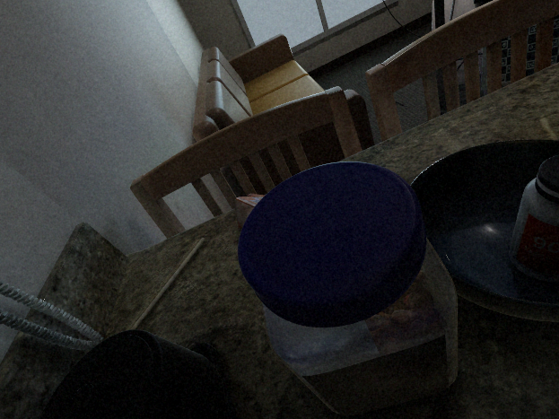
The wooden chair near 437,45 sits 0.551 m from the camera.
Between the coiled cord near 45,332 and pixel 309,263, the greater distance from the camera belongs to the coiled cord near 45,332.
The distance separating the coiled cord near 45,332 and the wooden chair near 437,45 is roughly 0.746 m.
Pixel 249,371 and pixel 210,377 sit about 0.051 m from each other.
A straight line from pixel 205,267 to pixel 353,179 would be 0.323 m long.
In this image, the depth of pixel 205,267 is roughly 0.451 m.
Between pixel 353,179 and pixel 210,377, the one lying at greater depth is pixel 210,377.
